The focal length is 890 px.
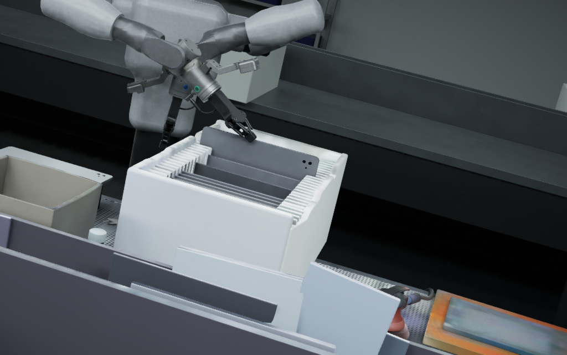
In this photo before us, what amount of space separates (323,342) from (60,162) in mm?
1133

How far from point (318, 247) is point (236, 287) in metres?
0.770

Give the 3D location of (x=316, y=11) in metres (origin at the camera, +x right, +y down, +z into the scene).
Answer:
(0.082, -0.410, 2.198)

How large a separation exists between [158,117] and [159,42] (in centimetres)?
44.3

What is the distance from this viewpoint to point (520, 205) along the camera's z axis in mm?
3773

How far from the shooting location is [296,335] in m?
1.346

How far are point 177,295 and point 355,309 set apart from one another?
28.1 centimetres

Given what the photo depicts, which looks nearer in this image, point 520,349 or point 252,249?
point 252,249

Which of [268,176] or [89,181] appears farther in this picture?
[268,176]

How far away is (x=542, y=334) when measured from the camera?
2017 mm

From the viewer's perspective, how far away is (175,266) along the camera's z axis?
145.9 centimetres

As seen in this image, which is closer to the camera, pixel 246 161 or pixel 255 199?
pixel 255 199

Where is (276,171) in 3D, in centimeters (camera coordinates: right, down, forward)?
(-1.8, -1.5, 212.1)

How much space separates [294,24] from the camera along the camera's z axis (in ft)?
7.246

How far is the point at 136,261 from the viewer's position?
1460 mm

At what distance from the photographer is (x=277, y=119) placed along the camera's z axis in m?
3.932

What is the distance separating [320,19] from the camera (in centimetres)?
220.7

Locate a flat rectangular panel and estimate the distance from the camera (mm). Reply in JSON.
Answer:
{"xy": [273, 288], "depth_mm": 1426}
